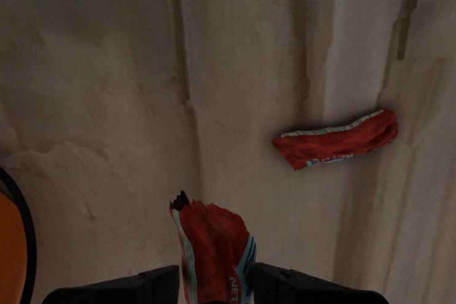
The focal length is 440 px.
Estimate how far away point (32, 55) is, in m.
0.300
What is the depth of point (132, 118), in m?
0.324
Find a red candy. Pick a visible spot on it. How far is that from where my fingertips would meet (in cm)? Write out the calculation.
Where the fingertips would meet: pixel (218, 271), depth ~ 20.9 cm
Red candy: pixel (204, 264), depth ~ 18.4 cm
Ahead = object depth - fingertip depth = 18.4 - 20.9 = -2.5 cm
Right of the fingertips ~ -0.6 cm
Down from the fingertips ~ -1.0 cm
Distance = sqrt(ahead**2 + right**2 + down**2) = sqrt((-2.5)**2 + (-0.6)**2 + (-1.0)**2) = 2.8 cm
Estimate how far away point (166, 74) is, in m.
0.306
